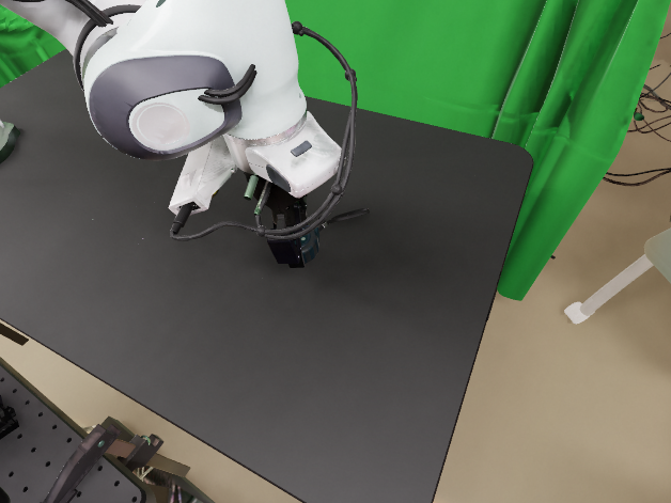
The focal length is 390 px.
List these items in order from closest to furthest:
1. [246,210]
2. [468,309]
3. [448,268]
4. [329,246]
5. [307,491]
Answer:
[307,491] → [468,309] → [448,268] → [329,246] → [246,210]

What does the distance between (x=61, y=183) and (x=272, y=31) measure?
685 millimetres

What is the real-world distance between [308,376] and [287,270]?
0.563 feet

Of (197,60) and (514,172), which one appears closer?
(197,60)

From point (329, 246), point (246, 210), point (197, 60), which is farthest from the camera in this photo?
point (246, 210)

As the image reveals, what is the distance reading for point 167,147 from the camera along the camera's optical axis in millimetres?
311

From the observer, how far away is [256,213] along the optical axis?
39.1 cm

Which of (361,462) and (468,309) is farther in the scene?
(468,309)

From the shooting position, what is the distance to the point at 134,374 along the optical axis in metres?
0.529

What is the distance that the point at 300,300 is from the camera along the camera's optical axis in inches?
22.76

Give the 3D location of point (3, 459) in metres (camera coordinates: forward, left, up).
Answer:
(0.472, 0.400, -0.252)

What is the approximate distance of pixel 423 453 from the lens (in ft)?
1.473

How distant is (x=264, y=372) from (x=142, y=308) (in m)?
0.223

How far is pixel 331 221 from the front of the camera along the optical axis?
592mm

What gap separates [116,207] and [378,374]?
1.844 ft

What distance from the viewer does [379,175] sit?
72.2 cm

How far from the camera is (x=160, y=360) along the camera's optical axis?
53.8 centimetres

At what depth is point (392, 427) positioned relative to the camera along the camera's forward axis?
1.533ft

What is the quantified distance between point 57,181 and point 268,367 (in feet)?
1.998

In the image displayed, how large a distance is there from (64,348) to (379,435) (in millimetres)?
458

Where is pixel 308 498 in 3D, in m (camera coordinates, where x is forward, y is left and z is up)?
(0.431, 0.030, -0.273)

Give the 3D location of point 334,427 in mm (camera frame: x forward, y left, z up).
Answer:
(472, 0, -213)

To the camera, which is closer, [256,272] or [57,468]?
[57,468]
